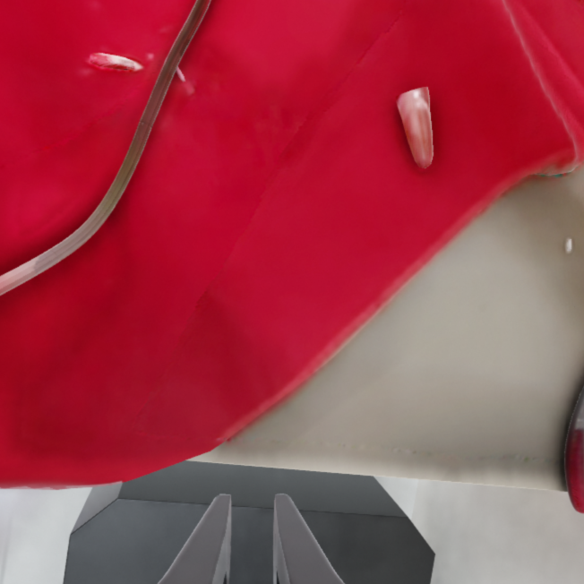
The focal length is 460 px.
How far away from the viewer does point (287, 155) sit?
0.180m

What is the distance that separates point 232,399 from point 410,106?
131 mm

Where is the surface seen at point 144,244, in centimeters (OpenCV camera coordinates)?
(-5.4, -1.7, 17.0)

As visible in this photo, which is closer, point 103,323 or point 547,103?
point 103,323

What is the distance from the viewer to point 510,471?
8.21 inches

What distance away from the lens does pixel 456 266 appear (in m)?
0.198

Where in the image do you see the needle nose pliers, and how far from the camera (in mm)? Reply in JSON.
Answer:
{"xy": [580, 469], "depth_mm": 203}

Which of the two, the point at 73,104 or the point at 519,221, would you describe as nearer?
the point at 73,104

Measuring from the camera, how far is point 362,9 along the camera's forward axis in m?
0.183

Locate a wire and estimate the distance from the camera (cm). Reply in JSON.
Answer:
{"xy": [72, 243], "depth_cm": 14.6}

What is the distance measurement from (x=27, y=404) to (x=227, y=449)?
2.95 inches

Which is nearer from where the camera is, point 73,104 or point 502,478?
point 73,104

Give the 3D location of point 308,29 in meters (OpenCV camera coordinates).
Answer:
(0.006, -0.101, 0.180)

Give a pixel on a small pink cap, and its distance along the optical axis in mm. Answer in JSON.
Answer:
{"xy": [419, 116], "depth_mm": 179}

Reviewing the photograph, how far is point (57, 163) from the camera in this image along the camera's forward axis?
0.503ft

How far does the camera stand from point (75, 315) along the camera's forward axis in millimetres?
164

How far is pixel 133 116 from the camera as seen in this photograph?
0.166 meters

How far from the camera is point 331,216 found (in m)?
0.185

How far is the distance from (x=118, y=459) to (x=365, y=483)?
82.9 cm

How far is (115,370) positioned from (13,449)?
0.044m
